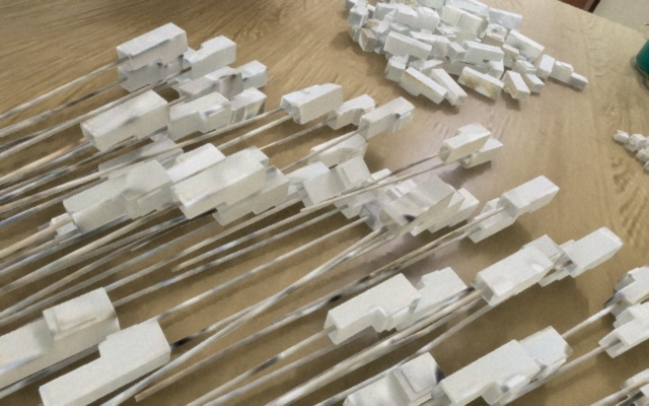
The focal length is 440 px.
> Taking 200 mm as the threshold, is point <283, 370> beyond it from the camera? Answer in JSON.
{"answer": false}
> Which one is more distant from the lens: point <472, 390> or the white connectors @ <376, 200>? Answer in JSON.
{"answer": "white connectors @ <376, 200>"}
> When you look at this photo, can you tell me which of the two, point <404, 76> or point <176, 75>, is positioned farther away from the camera that took it? Answer in JSON.
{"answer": "point <404, 76>"}
